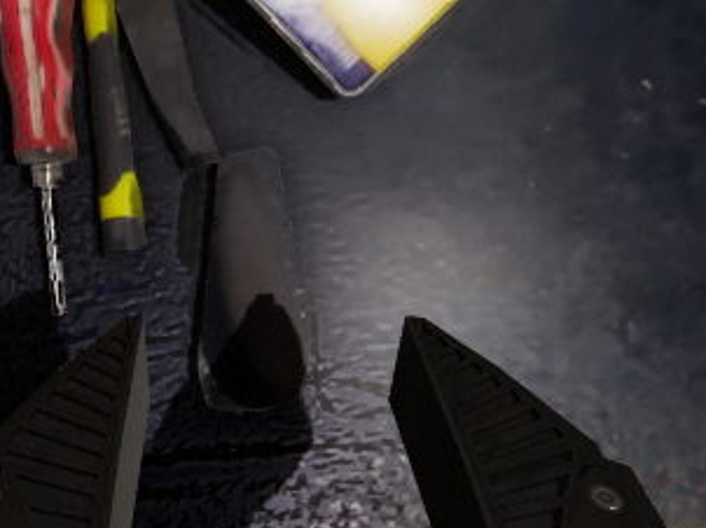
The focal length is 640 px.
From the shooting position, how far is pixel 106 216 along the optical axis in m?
0.202

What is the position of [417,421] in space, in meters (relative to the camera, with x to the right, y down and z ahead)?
(0.012, 0.034, 0.145)

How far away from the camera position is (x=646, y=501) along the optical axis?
12.1 cm

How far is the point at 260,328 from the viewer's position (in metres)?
0.213

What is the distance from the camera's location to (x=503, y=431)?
5.12 inches

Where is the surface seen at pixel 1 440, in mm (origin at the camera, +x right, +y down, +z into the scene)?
(-64, 32, 106)

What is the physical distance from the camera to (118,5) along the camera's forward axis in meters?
0.208

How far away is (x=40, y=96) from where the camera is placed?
0.615 ft

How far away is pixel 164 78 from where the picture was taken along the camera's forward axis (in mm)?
211

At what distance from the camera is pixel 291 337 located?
0.708 ft

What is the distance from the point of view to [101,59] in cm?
20.3
